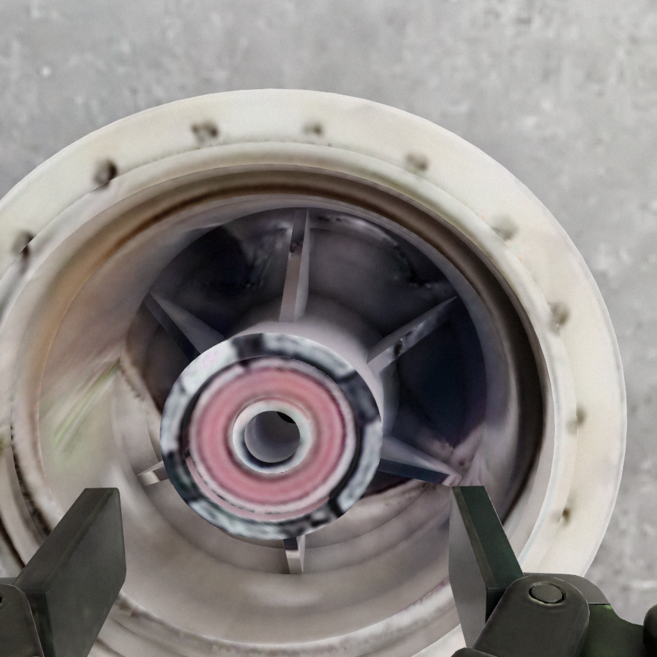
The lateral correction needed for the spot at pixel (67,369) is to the left.
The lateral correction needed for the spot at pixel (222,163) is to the left.
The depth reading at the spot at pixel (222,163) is 6 inches.
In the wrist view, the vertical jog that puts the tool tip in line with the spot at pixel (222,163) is 3 inches up.
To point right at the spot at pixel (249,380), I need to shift 0 inches to the left and 1 inch up.
